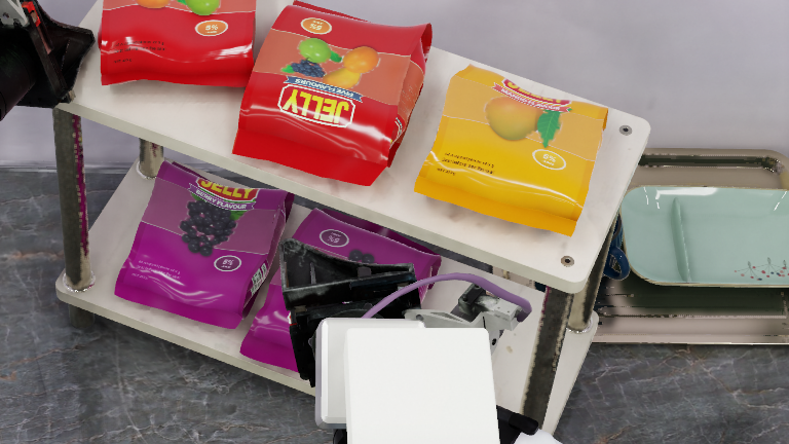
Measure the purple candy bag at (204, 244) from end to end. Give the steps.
Actual size ≈ 13.4 cm
Edges: (139, 222), (270, 267)
Apparent size = √((270 − 139)² + (267 − 222)²) = 139 px
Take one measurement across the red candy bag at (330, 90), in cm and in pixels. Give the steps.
Actual size ≈ 13.9 cm
Edges: (251, 73), (413, 108)
Apparent size = √((413 − 251)² + (108 − 73)²) = 166 px
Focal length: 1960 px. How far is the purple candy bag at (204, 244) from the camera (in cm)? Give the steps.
Distance from the camera = focal length × actual size ÷ apparent size = 1960 × 13.4 ÷ 139 = 188.9 cm
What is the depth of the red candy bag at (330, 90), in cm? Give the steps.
Distance from the camera = focal length × actual size ÷ apparent size = 1960 × 13.9 ÷ 166 = 164.1 cm
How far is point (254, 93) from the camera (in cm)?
163.1
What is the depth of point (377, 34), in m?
1.68
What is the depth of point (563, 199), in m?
1.58
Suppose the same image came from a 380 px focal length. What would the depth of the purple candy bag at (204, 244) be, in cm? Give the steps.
Distance from the camera = focal length × actual size ÷ apparent size = 380 × 13.4 ÷ 139 = 36.6 cm
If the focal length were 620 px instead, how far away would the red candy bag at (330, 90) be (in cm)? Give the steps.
Distance from the camera = focal length × actual size ÷ apparent size = 620 × 13.9 ÷ 166 = 51.9 cm
